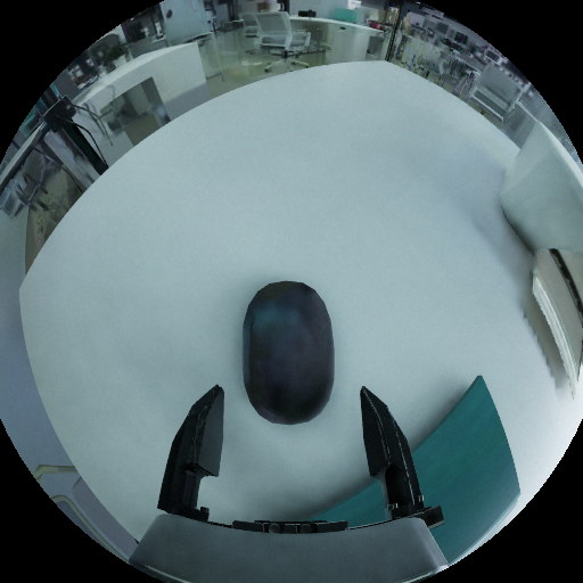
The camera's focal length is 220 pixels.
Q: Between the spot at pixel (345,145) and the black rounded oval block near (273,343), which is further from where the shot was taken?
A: That would be the spot at pixel (345,145).
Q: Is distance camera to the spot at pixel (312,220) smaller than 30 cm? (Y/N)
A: Y.
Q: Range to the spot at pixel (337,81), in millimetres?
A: It's roughly 305 mm from the lens.
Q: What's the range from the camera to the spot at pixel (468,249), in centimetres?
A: Estimated at 18.7 cm.
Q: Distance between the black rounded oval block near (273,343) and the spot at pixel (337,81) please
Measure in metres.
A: Best guess: 0.520 m.
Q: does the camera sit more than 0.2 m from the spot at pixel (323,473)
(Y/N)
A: N.
